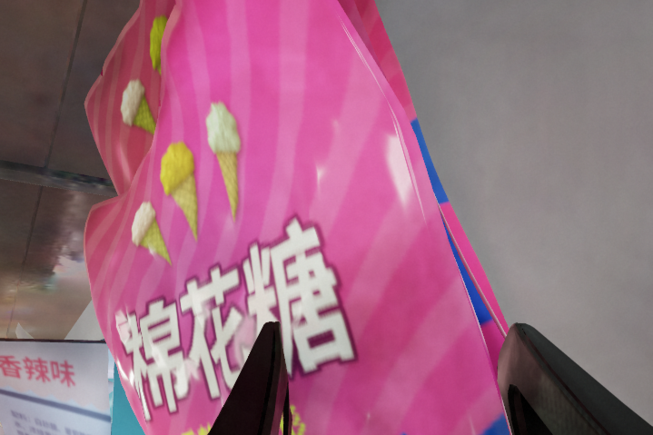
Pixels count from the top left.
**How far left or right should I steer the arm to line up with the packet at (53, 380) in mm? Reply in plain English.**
Laterally, the packet at (53, 380) lies away from the gripper tips by 140 mm to the left.

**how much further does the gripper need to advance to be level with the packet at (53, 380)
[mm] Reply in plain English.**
Along where the gripper points, the separation between its tips and the packet at (53, 380) is 73 mm.

